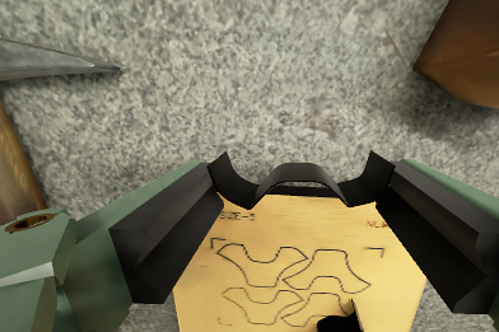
Gripper-frame vertical error to the hammer at 18,185? A rough figure will do.
2 cm down
To get my fingers lined up with the hammer at 18,185, which way and how far do I move sideways? A rough figure will do.
20 cm to the left
how far forward along the approach axis is the hammer at 18,185 relative to the finger tips
A rough figure will do.
approximately 4 cm
